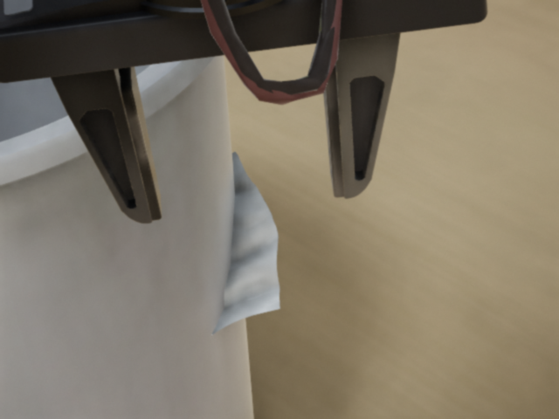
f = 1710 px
Please report the distance between the lens and the white wrapper at x=256, y=289. I need it in mm. Reply in plain English.
Answer: Estimated at 666 mm.
camera to point x=440, y=183 distance pls
I need it in mm. Reply in plain English.
Answer: It's about 897 mm away.
2300 mm: is point x=458, y=29 farther than that from the camera? True or false?
Answer: False.
Which is nearer to us in this shot, point x=353, y=190 or point x=41, y=418? Reply in plain English.
Answer: Pretty sure it's point x=353, y=190.
How far into the scene is point x=141, y=152, counting from the camera (mm)? Reply in plain English.
Answer: 434 mm or so.
How far is point x=32, y=151 from me, looking through this camera (mm)? Reply in plain English.
Answer: Somewhere near 533 mm.
What is the distance between the camera and point x=442, y=234 (mm)? Reply in plain English.
Answer: About 863 mm.
